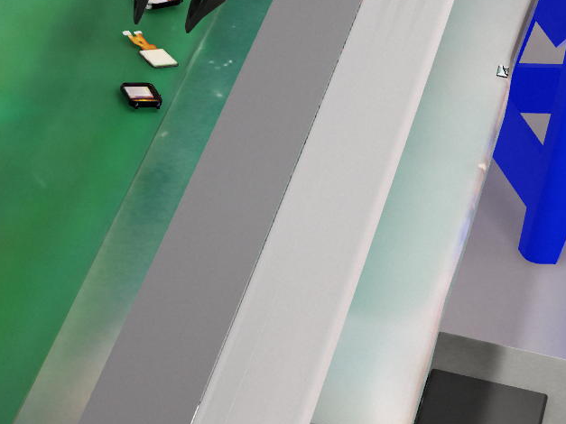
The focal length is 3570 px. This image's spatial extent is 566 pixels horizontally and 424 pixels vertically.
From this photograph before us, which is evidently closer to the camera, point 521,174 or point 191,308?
point 191,308

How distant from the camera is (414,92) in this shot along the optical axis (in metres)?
2.485

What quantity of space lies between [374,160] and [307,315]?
0.752 ft

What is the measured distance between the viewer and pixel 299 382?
2.099m

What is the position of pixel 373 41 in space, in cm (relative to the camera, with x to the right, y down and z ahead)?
(6.4, -12.1, 254.3)

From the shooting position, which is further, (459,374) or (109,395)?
(459,374)

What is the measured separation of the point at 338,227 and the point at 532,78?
3226 mm

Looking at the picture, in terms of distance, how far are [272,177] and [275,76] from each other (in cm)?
15.4

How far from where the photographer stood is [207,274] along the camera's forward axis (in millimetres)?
2198

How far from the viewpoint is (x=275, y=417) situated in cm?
206.0

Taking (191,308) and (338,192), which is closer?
(191,308)

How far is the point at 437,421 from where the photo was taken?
4.361m

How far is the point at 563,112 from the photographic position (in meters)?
5.146

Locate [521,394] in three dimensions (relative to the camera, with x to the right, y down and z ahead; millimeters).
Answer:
(297, 228, 4452)

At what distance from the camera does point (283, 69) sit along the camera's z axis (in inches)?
97.52

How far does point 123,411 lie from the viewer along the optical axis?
2038mm

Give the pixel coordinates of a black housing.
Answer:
(142, 93)

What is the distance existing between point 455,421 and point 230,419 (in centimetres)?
233.4
